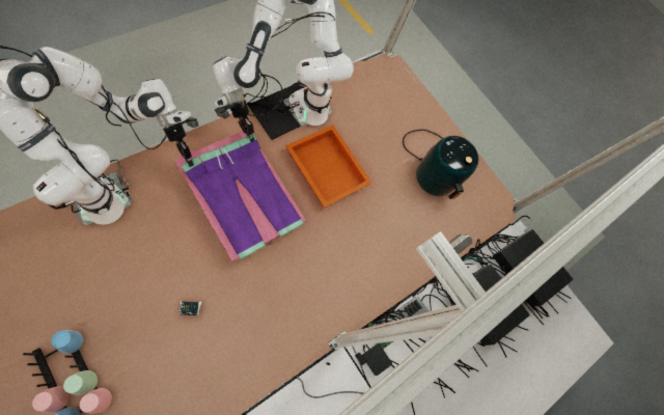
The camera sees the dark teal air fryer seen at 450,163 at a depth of 5.8 ft.
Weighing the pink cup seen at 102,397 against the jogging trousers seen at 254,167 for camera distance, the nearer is the pink cup.
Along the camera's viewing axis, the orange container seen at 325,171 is 6.3 ft out.
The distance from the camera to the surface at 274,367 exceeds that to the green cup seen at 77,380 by 0.8 ft.
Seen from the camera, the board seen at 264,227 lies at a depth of 5.6 ft.
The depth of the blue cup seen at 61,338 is 4.5 ft.
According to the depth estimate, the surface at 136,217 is 5.5 ft from the camera.
